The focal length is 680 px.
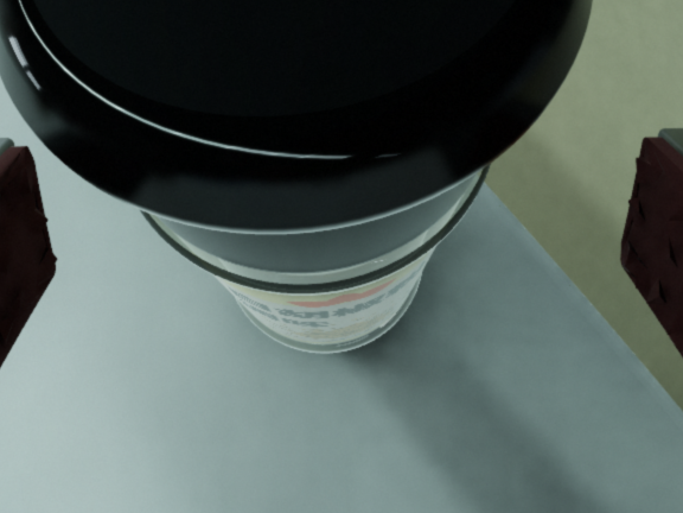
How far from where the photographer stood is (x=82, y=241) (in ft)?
0.469

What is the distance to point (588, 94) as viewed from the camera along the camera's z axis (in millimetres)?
972

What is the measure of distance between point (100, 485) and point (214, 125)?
4.81 inches

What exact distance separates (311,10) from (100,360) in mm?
121

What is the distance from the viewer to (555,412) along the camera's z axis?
0.441 feet

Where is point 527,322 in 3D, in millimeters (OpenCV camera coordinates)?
(39, 14, 139)

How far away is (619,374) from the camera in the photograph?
0.136 m

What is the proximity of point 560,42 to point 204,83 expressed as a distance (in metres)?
0.020

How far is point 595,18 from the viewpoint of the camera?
100.2cm

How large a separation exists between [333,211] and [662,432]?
127 millimetres

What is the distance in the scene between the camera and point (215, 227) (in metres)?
0.036

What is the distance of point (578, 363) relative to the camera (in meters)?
0.137

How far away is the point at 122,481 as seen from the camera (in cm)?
13.2

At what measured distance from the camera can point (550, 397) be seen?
0.444 ft

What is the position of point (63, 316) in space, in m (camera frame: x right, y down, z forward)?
(-0.060, 0.014, 0.139)

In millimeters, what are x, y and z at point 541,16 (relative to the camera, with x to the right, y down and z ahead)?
(11, -13, 34)

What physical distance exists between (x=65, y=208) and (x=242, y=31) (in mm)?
125
